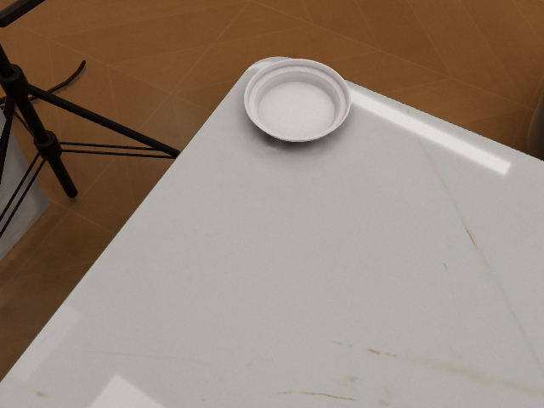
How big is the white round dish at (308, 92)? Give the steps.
True span ≈ 9.2 cm
Opposite edges: (244, 100), (351, 100)
Span in the image = 351 − 244 = 107 px
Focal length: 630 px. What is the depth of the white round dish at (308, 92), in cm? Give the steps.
Depth = focal length × true span ÷ span in the image = 630 × 9.2 ÷ 107 = 54.2 cm
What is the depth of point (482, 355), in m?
0.441
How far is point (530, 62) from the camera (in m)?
1.615
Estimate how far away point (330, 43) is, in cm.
165.6
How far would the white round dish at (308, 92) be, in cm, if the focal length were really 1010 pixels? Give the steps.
Depth = focal length × true span ÷ span in the image = 1010 × 9.2 ÷ 107 = 86.8 cm
